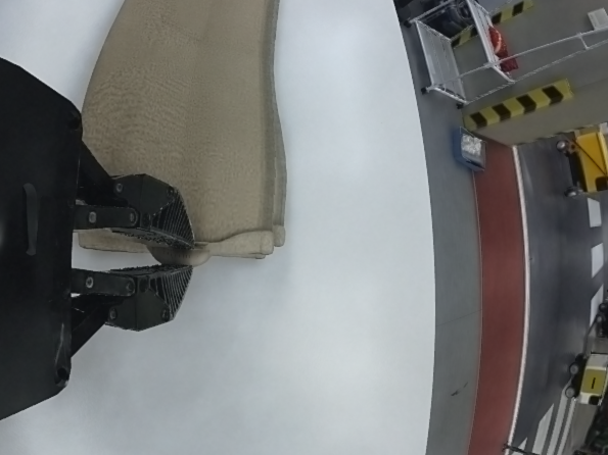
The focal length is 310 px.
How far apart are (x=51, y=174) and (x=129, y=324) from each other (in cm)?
7.6

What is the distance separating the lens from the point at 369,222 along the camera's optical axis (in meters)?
0.35

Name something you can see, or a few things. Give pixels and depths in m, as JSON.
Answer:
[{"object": "blue bin", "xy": [459, 157], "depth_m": 1.725}, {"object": "rack", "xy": [432, 66], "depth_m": 1.651}]

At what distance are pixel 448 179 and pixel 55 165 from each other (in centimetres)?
189.5

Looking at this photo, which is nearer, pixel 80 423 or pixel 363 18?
pixel 80 423

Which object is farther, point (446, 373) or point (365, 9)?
point (446, 373)

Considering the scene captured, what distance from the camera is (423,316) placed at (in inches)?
14.90

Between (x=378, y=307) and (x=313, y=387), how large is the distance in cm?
11.5

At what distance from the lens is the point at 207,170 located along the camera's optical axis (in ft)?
0.71

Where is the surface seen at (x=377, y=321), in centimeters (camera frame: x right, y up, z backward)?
(8.4, -10.8, -34.2)

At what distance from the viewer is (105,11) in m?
0.22

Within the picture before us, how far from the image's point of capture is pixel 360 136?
0.35 meters

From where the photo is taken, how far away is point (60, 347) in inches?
2.37

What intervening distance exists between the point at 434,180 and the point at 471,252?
54.0cm

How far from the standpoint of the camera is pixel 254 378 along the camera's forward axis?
27.0 cm

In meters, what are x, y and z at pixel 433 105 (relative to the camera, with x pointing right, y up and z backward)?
(0.800, 0.748, -1.723)

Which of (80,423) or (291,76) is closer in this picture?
(80,423)

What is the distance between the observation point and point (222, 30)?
0.26 meters
